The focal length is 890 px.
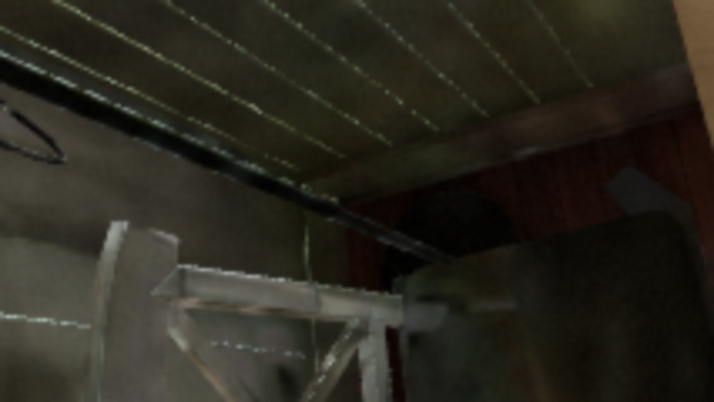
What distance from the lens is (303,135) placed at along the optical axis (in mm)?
1542

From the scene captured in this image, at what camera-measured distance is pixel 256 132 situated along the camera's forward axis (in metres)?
1.513

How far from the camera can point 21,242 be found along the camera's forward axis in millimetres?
1121

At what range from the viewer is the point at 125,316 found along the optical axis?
873mm

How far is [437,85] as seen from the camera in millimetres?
1405

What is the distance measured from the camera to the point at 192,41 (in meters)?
1.204

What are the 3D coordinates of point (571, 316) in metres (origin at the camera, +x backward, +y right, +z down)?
(-1.066, 0.261, 0.138)

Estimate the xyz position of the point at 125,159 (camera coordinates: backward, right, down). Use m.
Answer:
(-1.291, -0.312, -0.062)

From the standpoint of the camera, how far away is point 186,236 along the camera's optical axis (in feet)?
4.499

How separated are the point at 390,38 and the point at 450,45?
9.6 centimetres

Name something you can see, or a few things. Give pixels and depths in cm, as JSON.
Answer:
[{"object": "dark seat", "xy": [541, 346], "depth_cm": 107.6}]

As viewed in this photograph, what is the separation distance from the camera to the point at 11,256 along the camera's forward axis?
43.45 inches
